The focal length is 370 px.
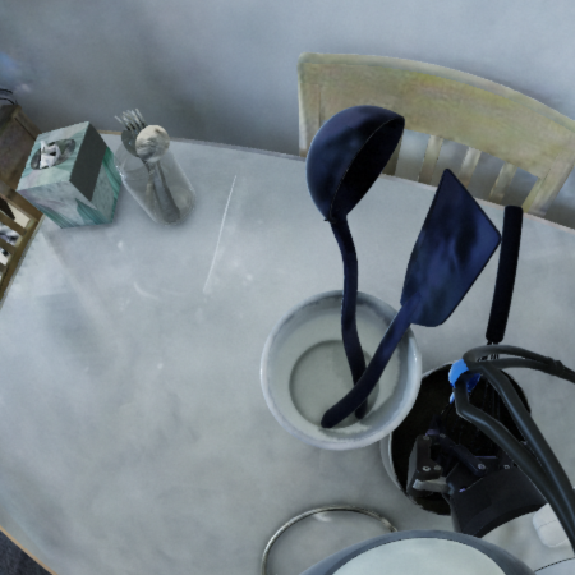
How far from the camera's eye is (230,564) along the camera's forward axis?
371mm

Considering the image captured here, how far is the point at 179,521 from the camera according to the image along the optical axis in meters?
0.394

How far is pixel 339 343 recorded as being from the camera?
1.460 ft

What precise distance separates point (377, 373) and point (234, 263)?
0.887ft

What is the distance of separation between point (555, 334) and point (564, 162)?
235mm

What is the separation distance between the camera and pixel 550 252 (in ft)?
1.500

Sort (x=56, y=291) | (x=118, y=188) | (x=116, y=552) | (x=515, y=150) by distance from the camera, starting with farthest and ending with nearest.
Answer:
(x=118, y=188) → (x=56, y=291) → (x=515, y=150) → (x=116, y=552)

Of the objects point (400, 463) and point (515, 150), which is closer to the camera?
point (400, 463)

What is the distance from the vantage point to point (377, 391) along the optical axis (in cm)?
42.0

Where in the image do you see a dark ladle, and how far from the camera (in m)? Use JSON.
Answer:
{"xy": [348, 150], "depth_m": 0.178}

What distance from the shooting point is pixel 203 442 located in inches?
16.81

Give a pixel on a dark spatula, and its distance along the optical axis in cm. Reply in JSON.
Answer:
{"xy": [442, 284], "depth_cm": 21.7}

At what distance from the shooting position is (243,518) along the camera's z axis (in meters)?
0.392

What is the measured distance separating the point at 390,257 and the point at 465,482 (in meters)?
0.305

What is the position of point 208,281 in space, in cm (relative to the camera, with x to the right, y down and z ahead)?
(-10.6, -0.7, 49.6)

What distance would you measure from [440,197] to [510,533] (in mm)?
213

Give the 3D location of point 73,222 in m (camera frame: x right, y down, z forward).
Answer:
(-0.354, -0.104, 0.538)

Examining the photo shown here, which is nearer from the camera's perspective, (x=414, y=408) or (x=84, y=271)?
(x=414, y=408)

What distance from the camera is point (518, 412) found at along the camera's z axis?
0.107 meters
